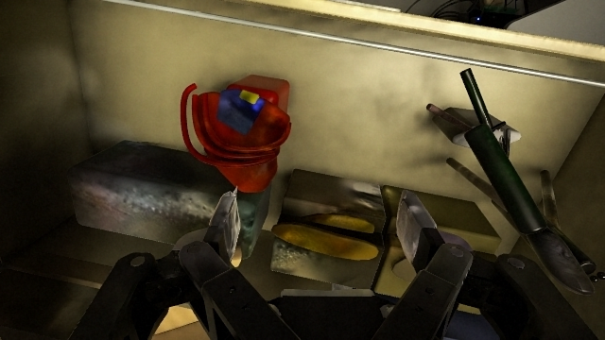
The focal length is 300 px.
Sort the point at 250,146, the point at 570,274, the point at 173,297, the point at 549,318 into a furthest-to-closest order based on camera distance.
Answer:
1. the point at 250,146
2. the point at 570,274
3. the point at 173,297
4. the point at 549,318

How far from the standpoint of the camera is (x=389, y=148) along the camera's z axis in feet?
1.31

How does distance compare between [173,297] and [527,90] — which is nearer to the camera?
[173,297]

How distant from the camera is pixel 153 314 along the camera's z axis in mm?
114

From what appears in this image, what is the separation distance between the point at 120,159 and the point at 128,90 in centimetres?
9.9

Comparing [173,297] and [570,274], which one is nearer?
[173,297]

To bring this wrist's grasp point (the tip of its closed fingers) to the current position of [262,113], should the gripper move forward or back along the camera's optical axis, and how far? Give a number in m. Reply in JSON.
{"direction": "forward", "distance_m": 0.114}

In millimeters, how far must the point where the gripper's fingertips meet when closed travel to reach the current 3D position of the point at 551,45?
178

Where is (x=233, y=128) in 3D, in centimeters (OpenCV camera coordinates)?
(-6.7, -4.0, 29.2)

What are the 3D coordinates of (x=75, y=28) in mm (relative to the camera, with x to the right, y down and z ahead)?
(-290, -180, 386)

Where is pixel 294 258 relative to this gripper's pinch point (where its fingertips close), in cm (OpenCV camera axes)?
(-1.8, 8.9, 17.1)

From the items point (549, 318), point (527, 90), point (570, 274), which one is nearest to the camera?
point (549, 318)

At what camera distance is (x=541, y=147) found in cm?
37.5

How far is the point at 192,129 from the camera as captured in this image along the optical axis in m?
0.43

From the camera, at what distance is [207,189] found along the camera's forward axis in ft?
1.16

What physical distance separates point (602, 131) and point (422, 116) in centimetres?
18.9

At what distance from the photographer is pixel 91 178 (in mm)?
349

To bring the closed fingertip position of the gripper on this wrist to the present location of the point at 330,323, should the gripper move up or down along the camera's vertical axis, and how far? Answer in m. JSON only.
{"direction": "down", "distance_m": 0.031}

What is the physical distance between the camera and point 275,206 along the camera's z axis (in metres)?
0.46

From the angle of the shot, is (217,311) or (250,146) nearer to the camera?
(217,311)

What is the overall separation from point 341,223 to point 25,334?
1.084ft

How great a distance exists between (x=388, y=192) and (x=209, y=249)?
32.3 cm

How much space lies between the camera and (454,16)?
4.008ft

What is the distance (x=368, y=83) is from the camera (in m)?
0.37

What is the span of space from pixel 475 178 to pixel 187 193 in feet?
1.01

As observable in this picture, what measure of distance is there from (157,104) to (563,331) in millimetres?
450

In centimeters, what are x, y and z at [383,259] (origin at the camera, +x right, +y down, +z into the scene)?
(9.2, 10.2, 34.6)
